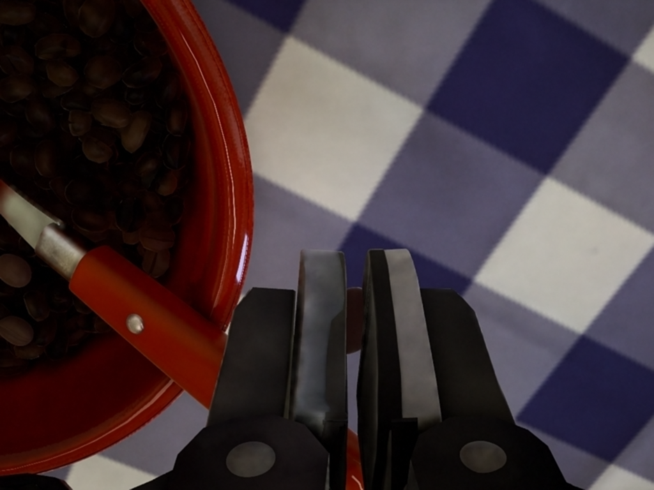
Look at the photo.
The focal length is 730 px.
Measured point to point, the red-handled spoon at [186, 357] and the bean at [15, 270] are 5.6 centimetres apart.
By my estimate, the red-handled spoon at [186, 357] is 16.6 centimetres from the camera.
For the point at [405, 442] versus the point at [3, 411], closer to the camera is the point at [405, 442].
Seen from the camera, the bean at [15, 270] lies at a depth of 18.8 centimetres.
The depth of the point at [482, 71] is 20.5 centimetres.
The distance from the camera to the point at [403, 62] comes out to 20.4 centimetres.
The distance from the point at [233, 242] to the point at [3, 411] is 9.2 centimetres.
